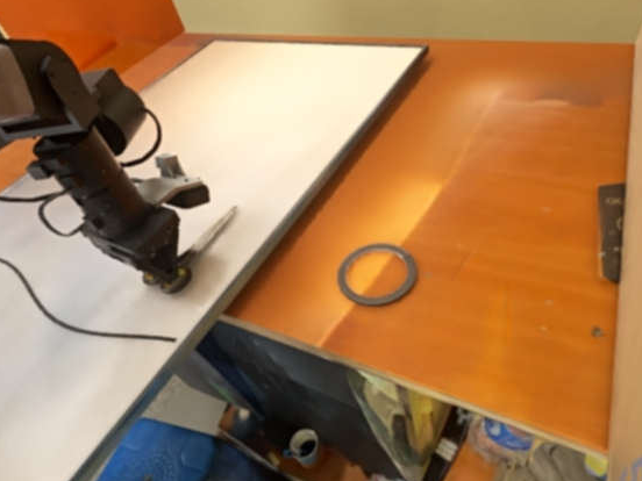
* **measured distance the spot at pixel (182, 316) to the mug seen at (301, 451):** 110 centimetres
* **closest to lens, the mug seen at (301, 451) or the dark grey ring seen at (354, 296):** the dark grey ring
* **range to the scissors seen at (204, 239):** 60 centimetres
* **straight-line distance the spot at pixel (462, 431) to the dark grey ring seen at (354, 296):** 48 centimetres
